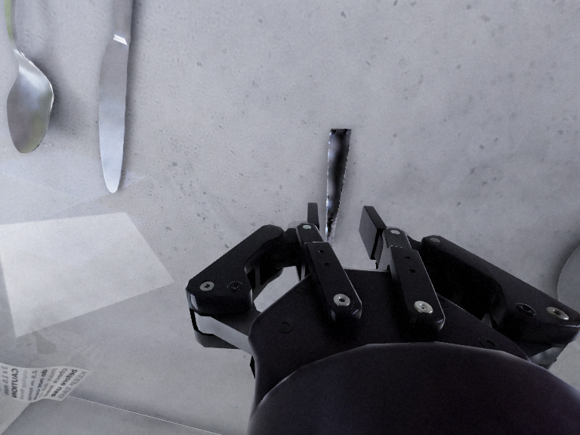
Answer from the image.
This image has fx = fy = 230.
the table knife at (118, 84) depth value (centimetres) ... 17
lens-to-silver spoon at (34, 94) distance (centimetres) ... 18
point (553, 112) depth value (centimetres) ... 16
distance from camera to point (527, 233) (centimetres) ... 20
nearest to cam (point (493, 245)|point (100, 74)) ... point (100, 74)
point (317, 158) depth (centimetres) ... 18
lens-to-point (293, 177) distance (centimetres) ... 19
range point (293, 177) to the silver spoon at (34, 94) (centimetres) ... 21
